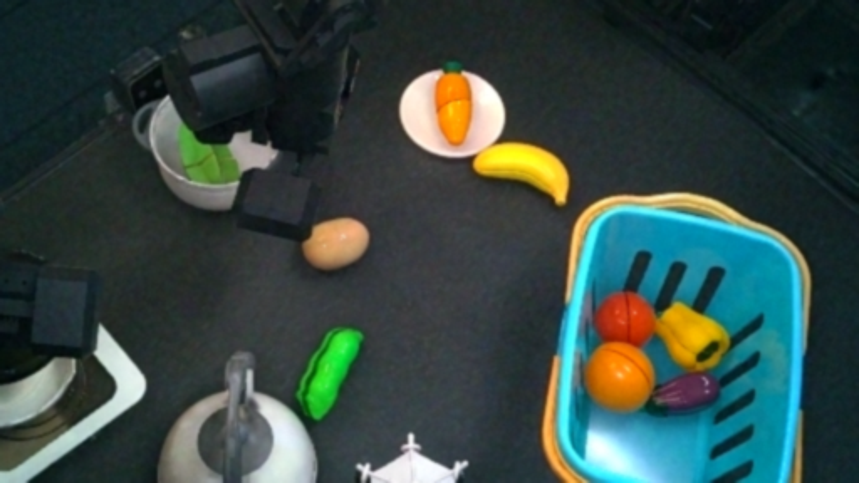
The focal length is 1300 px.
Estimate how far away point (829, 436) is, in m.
1.107
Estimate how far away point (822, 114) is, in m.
1.276
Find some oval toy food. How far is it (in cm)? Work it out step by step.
Pixel: (336, 244)
Opposite edges: (303, 254), (369, 232)
Apparent span = √((369 - 303)² + (254 - 232)²) = 70 px
True span ≈ 6.0 cm
Depth = focal length × true span / apparent span = 1300 × 6.0 / 70 = 111.4 cm
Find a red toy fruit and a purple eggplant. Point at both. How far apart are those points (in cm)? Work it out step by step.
Red toy fruit: pixel (613, 316), depth ≈ 108.8 cm
Purple eggplant: pixel (680, 398), depth ≈ 107.7 cm
Difference across the image ≈ 8.6 cm
Depth difference = 108.8 - 107.7 = 1.1 cm
Distance = √(difference across the image² + depth difference²) = √(8.6² + 1.1²) = 8.7 cm
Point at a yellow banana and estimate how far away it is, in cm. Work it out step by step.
Pixel: (495, 158)
Opposite edges: (484, 151), (568, 184)
Apparent span = √((568 - 484)² + (184 - 151)²) = 90 px
True span ≈ 8.3 cm
Depth = focal length × true span / apparent span = 1300 × 8.3 / 90 = 119.9 cm
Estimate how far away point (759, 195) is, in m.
1.221
